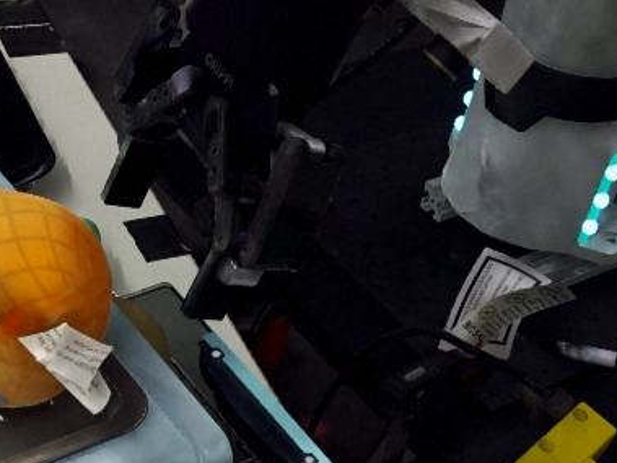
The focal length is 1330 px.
camera range to the point at (91,323) - 522 mm
depth to the point at (52,364) - 481 mm
further back: the point at (437,189) or the point at (525,400) - The point at (437,189)
farther target (the point at (541,136), the point at (240,35)) - The point at (541,136)
the point at (438,235) camera range - 1077 mm
measured distance the point at (52,364) to the point at (240,35) - 166 mm
